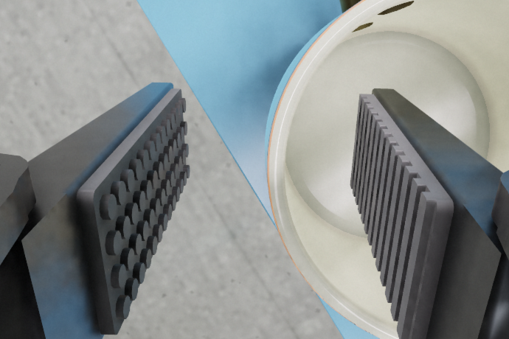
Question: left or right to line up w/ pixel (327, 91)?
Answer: right

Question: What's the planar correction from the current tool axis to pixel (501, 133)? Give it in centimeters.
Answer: 9.4 cm to the right, 2.6 cm down

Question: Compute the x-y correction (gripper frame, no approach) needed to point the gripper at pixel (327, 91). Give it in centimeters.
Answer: 2.3 cm to the right, 1.4 cm down

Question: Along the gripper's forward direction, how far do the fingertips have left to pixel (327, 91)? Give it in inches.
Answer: about 4.2 in

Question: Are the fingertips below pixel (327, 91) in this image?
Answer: yes

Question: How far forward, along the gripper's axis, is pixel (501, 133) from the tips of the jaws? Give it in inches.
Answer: about 3.4 in

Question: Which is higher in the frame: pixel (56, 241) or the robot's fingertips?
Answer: the robot's fingertips

